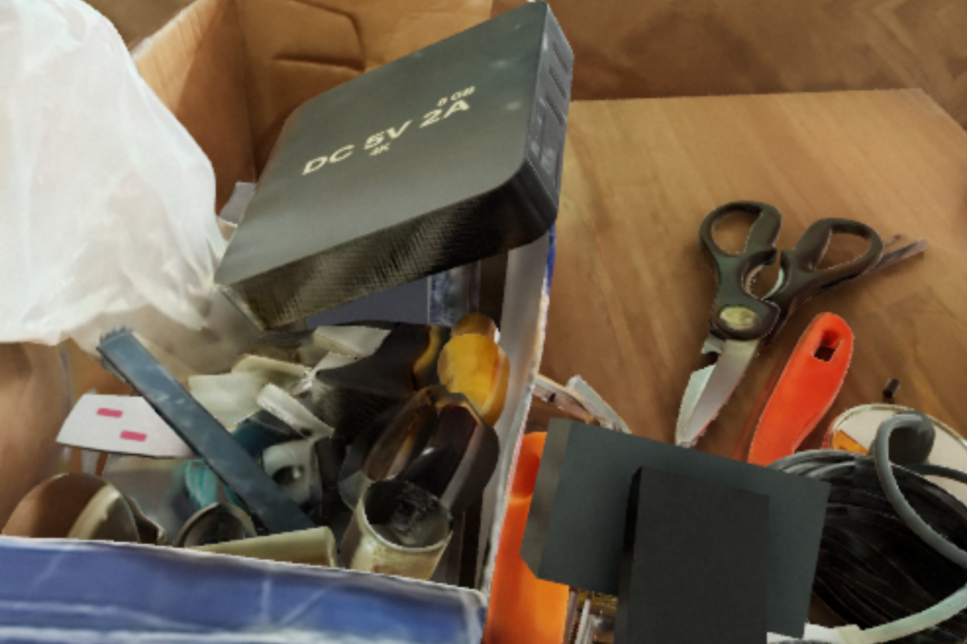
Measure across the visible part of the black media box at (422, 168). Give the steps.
True size ≈ 12.8 cm
Edge pixels: (222, 256), (568, 105)
Size in pixels = √((568 - 222)² + (256 - 105)²) = 378 px
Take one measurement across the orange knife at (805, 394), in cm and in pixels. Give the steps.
True size ≈ 2.1 cm
Edge pixels: (778, 381), (829, 407)
Size in pixels = √((829 - 778)² + (407 - 381)²) = 57 px
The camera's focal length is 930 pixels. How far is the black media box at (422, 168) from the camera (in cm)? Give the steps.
Distance = focal length × true size / size in pixels = 930 × 12.8 / 378 = 31.5 cm
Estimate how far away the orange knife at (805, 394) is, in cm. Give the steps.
Distance = focal length × true size / size in pixels = 930 × 2.1 / 57 = 34.3 cm
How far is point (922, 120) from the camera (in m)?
0.579
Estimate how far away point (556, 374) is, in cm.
38.6
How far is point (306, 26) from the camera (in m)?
0.448
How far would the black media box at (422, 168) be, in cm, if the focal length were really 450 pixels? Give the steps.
Distance = focal length × true size / size in pixels = 450 × 12.8 / 378 = 15.2 cm
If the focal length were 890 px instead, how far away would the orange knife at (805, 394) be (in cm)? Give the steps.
Distance = focal length × true size / size in pixels = 890 × 2.1 / 57 = 32.8 cm
